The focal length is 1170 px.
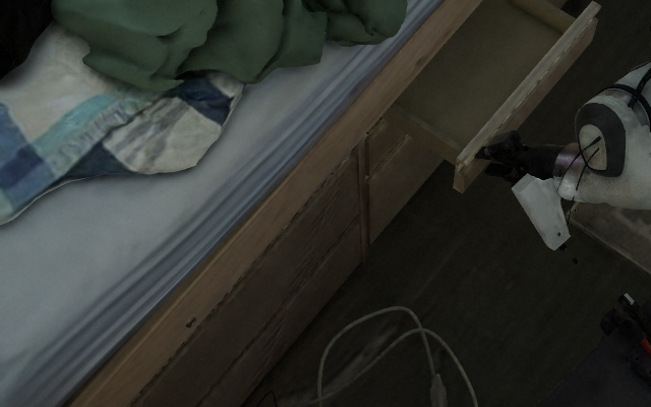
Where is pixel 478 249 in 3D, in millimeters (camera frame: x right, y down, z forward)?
(324, 98, 2481)

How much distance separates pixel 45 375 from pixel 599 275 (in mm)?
1421

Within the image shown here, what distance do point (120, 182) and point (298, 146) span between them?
0.254 metres

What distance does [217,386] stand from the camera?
2.168 metres

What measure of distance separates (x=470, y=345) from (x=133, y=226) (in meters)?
1.188

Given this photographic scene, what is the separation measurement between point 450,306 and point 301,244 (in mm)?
463

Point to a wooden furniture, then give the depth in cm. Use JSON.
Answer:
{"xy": [298, 304], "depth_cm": 228.1}

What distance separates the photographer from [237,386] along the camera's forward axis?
2249mm

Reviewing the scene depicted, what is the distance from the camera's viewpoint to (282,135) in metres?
1.460

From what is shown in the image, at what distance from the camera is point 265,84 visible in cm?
142.9

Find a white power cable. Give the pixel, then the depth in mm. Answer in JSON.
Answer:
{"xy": [436, 395], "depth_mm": 2308}

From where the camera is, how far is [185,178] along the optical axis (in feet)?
4.487

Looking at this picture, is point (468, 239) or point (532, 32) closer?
point (532, 32)

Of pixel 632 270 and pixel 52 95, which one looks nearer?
pixel 52 95

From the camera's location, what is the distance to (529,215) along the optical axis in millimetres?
1771

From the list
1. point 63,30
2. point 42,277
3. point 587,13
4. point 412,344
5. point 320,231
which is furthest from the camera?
point 412,344

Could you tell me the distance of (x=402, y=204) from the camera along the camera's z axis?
245.2cm

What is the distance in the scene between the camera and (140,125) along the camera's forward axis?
4.497 feet

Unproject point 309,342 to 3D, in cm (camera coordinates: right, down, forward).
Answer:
(-3.2, 28.4, 240.1)
